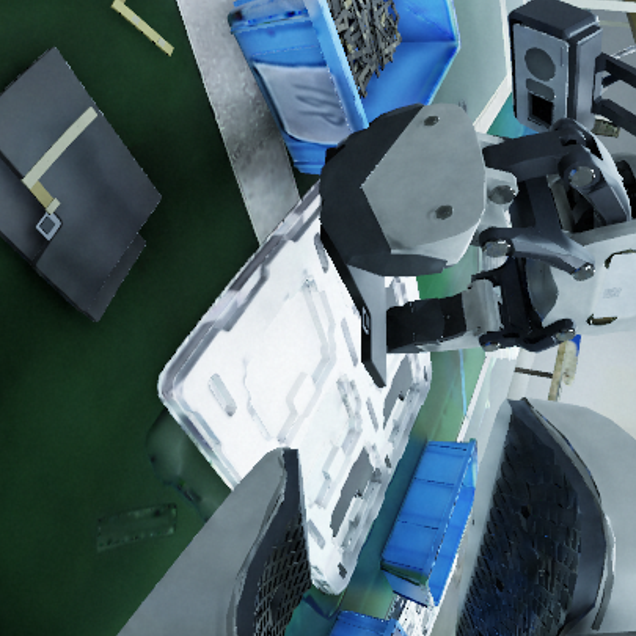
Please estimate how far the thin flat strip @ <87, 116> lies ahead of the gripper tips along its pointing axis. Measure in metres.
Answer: Still 0.115 metres.
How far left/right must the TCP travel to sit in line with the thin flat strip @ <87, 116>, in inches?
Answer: I'd say 4.2 inches to the left.
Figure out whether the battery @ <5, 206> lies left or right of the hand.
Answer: For the battery @ <5, 206>, it's left.
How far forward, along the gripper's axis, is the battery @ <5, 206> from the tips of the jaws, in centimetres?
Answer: Estimated 8.2 centimetres.
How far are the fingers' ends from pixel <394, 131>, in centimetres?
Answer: 11.2 centimetres away.
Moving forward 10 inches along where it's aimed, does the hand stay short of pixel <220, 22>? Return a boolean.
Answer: false
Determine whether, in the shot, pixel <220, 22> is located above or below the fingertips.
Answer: In the shot, pixel <220, 22> is above the fingertips.
